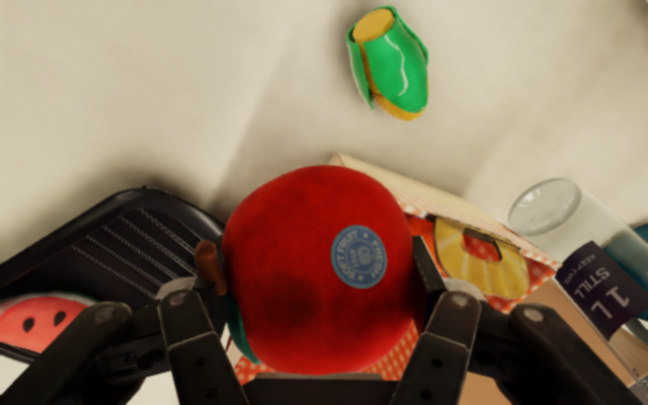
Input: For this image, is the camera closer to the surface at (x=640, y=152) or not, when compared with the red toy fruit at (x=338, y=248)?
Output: No
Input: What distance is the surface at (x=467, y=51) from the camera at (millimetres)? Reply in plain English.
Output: That's 257mm.
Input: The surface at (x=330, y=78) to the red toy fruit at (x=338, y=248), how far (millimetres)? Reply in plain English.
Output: About 175mm, straight-line.
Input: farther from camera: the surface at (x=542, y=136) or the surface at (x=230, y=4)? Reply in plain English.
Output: The surface at (x=542, y=136).
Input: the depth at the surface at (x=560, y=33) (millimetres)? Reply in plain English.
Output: Somewhere near 260mm.
